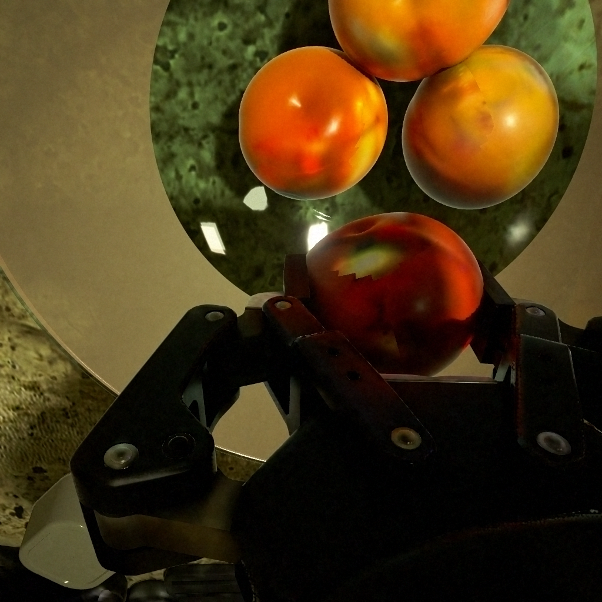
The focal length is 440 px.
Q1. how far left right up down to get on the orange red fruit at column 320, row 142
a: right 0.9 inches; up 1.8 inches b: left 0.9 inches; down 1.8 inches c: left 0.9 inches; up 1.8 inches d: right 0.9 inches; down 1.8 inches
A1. c

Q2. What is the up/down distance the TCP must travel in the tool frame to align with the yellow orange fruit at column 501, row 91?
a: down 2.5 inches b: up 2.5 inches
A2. b

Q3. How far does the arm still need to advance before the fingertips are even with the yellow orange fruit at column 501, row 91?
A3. 0.7 inches

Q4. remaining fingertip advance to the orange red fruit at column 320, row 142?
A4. 0.7 inches

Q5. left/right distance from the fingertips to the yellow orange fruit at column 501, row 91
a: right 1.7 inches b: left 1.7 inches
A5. a

